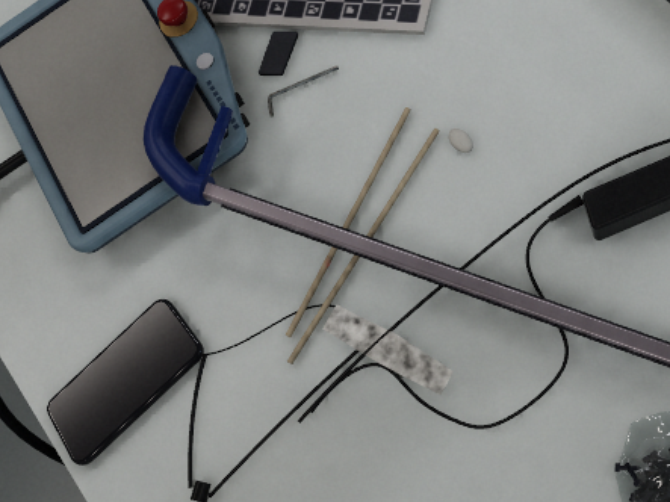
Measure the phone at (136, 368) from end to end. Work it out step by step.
Actual span: about 15.5 cm
Opposite edges: (61, 439), (185, 323)
Span in the image = sqrt((185 - 61)^2 + (439 - 323)^2) = 170 px
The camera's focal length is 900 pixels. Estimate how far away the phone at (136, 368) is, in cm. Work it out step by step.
Distance = focal length * actual span / span in the image = 900 * 15.5 / 170 = 82.1 cm
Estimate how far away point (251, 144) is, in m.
0.880
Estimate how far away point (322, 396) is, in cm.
78.9
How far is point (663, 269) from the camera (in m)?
0.760
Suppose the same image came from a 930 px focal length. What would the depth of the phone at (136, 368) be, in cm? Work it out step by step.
Distance = focal length * actual span / span in the image = 930 * 15.5 / 170 = 84.8 cm
